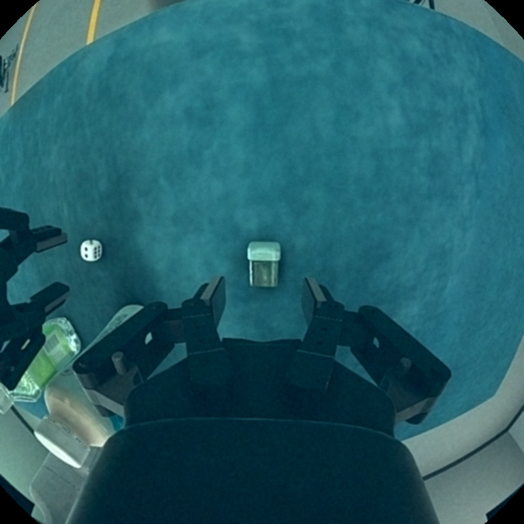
(1) you need to point at the white die - up or down in your camera picture?
Solution: Needs to go up.
(2) Before grasping, in my camera's picture, do I need to go up or down to point straight at the point at 370,157?
Solution: Up, in the image.
(3) Should the end effector go left or right so it's aligned with the white die?
Solution: Left!
(4) In which direction and by how much should the end effector translate sideways to align with the point at 370,157? In cm, please.
Solution: Should be 9.3 centimetres to the right.
